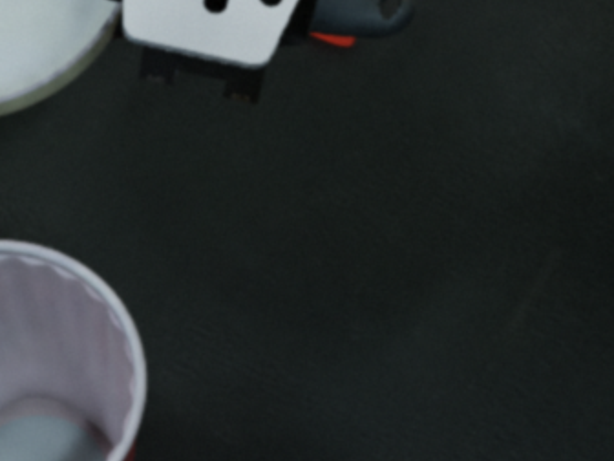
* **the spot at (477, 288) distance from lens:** 1141 mm.
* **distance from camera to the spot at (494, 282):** 1142 mm.
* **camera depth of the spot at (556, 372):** 1128 mm.
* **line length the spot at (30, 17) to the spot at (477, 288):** 203 mm.
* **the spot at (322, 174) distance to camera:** 1161 mm.
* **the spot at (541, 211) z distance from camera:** 1151 mm.
